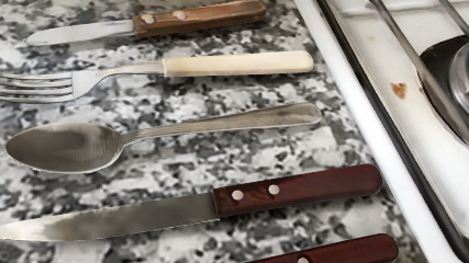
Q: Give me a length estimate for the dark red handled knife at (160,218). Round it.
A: about 8 in
